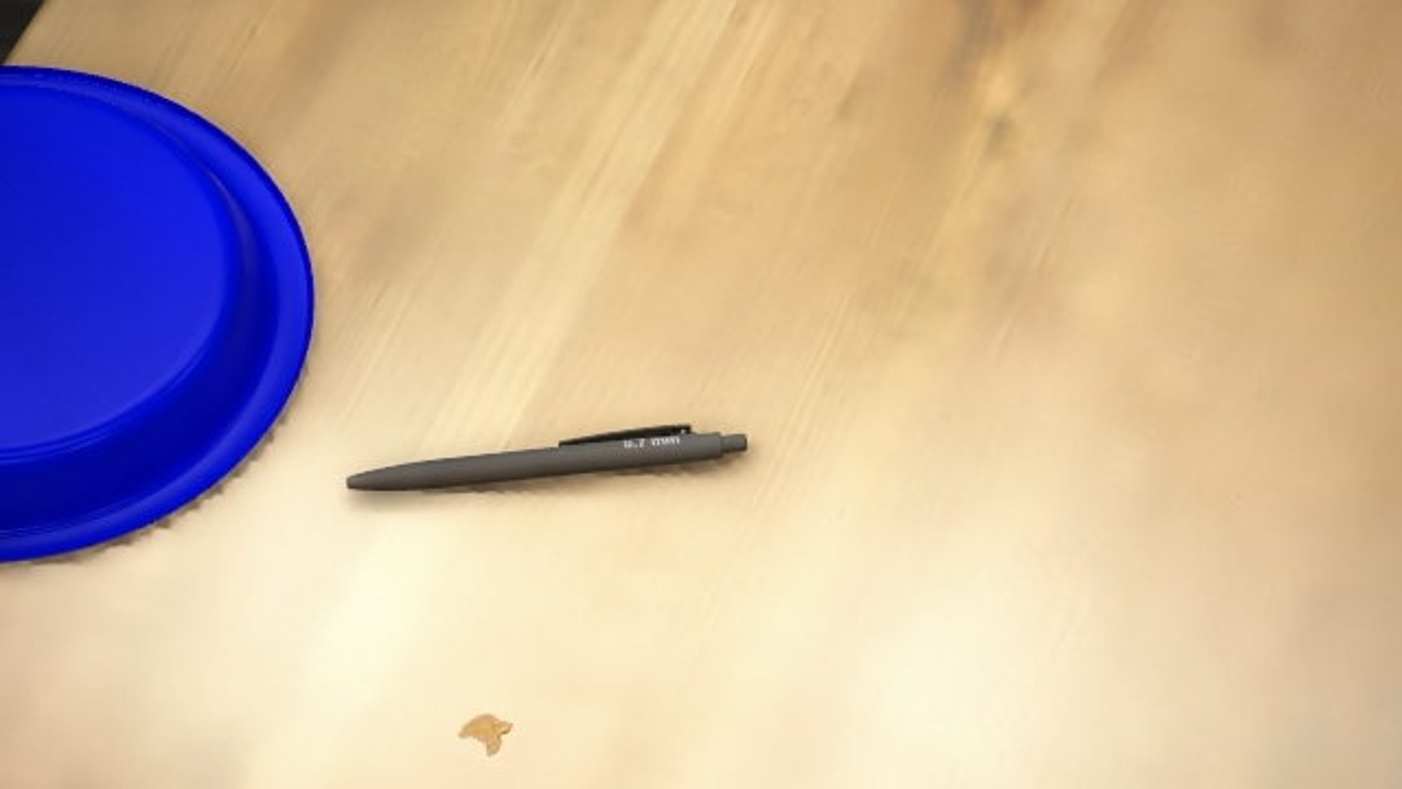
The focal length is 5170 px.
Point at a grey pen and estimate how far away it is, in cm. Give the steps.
Location: (428, 472)
Opposite edges: (346, 478), (746, 436)
Size in pixels = √((746 − 346)² + (478 − 436)²) = 402 px
Actual size ≈ 13.7 cm
Distance from the camera = focal length × actual size / size in pixels = 5170 × 13.7 / 402 = 176.2 cm
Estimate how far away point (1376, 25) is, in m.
1.91
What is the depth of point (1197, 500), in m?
1.77
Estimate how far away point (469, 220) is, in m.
1.84
